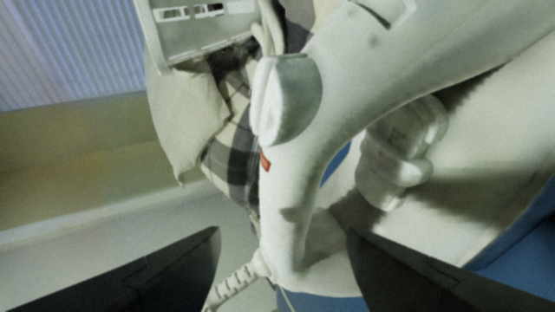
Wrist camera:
In the gripper frame, the vertical correction needed to align with the iron power cord is 7 cm down.
Before approaching pixel [462, 127], the arm must first move 8 cm right and 4 cm up.
In end-effector coordinates, the vertical delta from the gripper's pointing axis to pixel [270, 45] is 11 cm up.
The left/right gap between the gripper fingers and the iron power cord measures 3 cm left.
